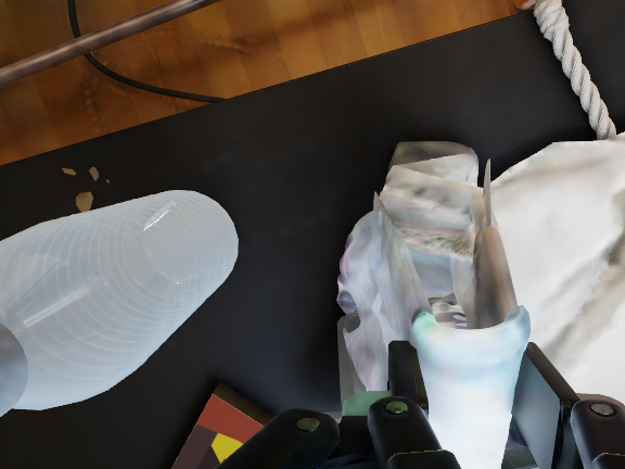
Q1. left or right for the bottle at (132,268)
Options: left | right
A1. left

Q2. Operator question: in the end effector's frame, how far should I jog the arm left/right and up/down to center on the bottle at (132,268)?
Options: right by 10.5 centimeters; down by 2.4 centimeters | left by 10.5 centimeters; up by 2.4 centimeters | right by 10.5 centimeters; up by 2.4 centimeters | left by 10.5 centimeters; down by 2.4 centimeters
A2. left by 10.5 centimeters; up by 2.4 centimeters

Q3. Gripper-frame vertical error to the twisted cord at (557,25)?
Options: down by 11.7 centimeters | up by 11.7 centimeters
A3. up by 11.7 centimeters

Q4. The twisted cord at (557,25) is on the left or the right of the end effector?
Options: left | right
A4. right

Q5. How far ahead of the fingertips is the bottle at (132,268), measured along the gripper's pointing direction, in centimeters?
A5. 2.6 centimeters

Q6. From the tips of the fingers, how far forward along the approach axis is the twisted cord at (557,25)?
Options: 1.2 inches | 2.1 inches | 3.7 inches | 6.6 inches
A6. 6.6 inches

